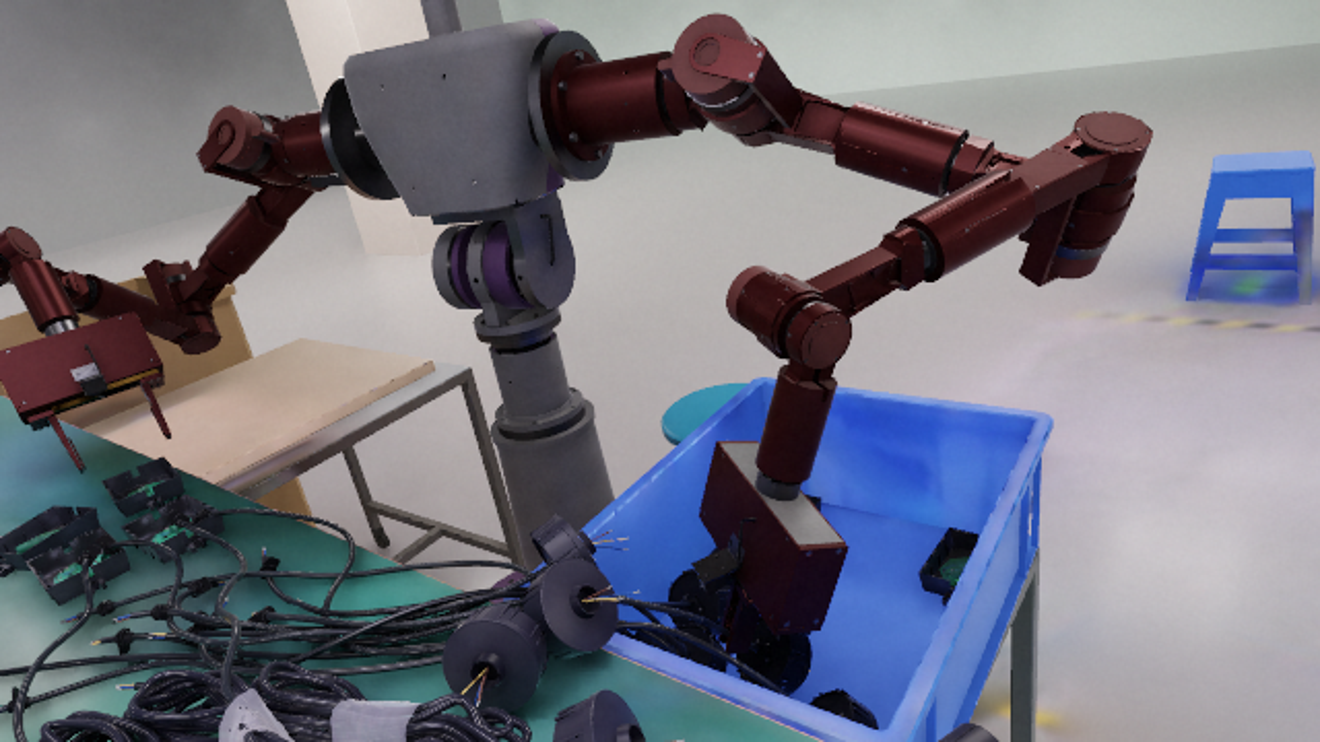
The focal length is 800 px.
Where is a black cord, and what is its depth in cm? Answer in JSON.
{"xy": [555, 592], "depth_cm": 59.0}
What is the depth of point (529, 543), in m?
1.232
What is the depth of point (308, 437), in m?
1.520
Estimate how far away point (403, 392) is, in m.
1.657
